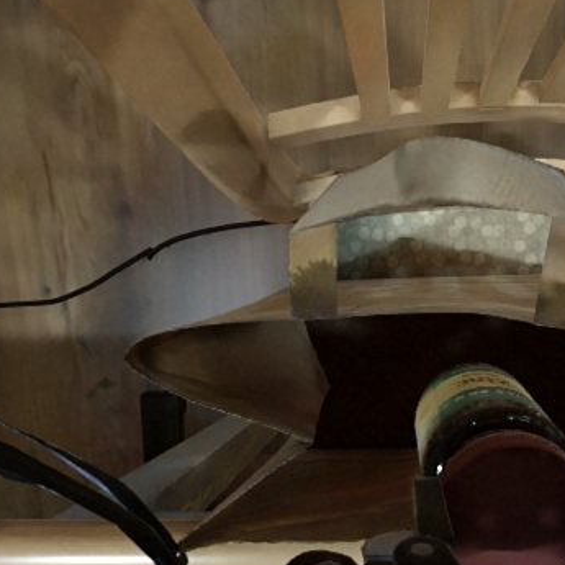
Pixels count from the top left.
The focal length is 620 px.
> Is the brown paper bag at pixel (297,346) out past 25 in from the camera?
No.
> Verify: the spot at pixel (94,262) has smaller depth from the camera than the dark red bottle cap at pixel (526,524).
No.
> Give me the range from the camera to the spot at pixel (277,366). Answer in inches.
16 in.
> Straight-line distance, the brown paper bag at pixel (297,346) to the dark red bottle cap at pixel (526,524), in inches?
14 in.
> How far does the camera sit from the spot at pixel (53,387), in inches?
47 in.
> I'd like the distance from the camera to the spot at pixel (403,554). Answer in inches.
4 in.
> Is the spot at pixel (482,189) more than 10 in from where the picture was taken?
No.
